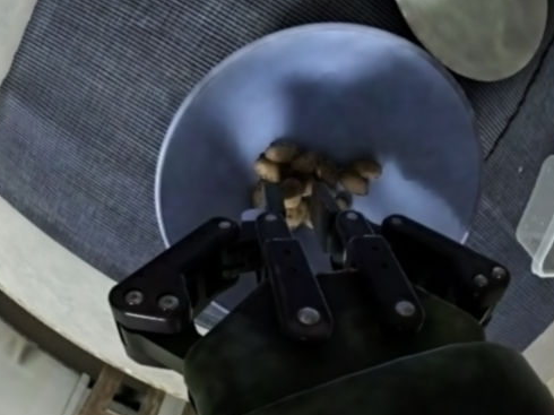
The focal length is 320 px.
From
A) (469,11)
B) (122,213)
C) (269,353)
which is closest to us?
(269,353)

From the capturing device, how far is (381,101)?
0.532 feet

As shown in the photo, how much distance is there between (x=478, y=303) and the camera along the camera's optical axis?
0.286 ft

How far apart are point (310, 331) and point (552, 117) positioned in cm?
27.0

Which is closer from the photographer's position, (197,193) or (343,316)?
(343,316)

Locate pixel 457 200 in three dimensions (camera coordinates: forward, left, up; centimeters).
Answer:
(14.7, -9.4, 0.1)

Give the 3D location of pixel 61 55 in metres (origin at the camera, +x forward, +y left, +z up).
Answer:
(0.156, 0.142, 0.096)

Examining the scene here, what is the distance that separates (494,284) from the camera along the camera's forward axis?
8.7 centimetres

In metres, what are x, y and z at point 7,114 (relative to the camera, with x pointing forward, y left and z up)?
(0.169, 0.202, 0.062)

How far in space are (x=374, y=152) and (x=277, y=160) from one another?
0.061 meters

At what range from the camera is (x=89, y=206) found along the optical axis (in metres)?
0.207

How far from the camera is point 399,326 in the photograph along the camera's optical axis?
0.234 ft

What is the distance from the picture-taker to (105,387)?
1.093ft

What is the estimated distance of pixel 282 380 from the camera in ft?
0.207

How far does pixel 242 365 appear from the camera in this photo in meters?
0.066

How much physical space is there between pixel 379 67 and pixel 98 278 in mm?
265

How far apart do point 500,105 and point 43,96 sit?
0.328 meters

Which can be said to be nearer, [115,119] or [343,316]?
[343,316]

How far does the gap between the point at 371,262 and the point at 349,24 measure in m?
0.080

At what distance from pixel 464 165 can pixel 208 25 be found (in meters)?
0.158

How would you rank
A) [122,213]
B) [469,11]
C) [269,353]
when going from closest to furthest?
[269,353], [469,11], [122,213]

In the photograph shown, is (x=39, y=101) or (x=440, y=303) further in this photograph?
(x=39, y=101)

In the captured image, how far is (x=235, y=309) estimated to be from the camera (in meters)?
0.084
